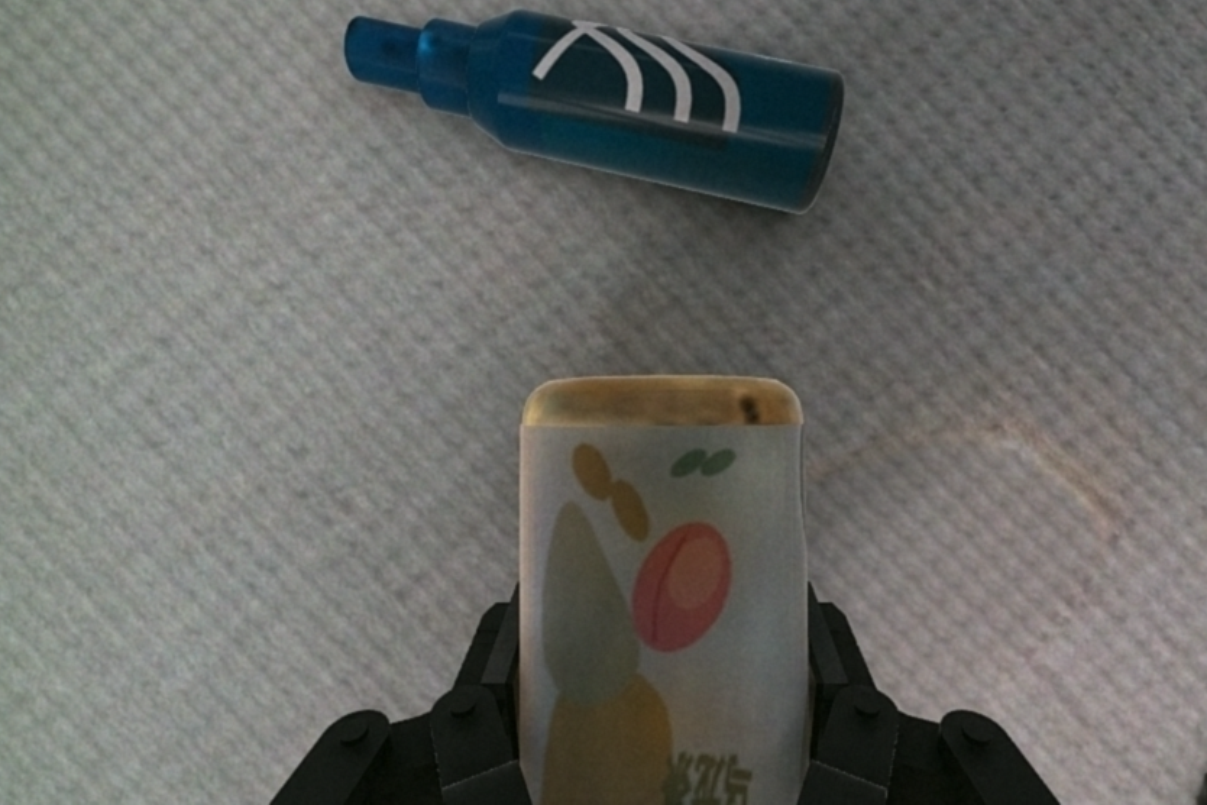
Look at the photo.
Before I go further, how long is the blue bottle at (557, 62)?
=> 0.147 m
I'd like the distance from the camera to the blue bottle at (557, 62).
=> 0.178 m
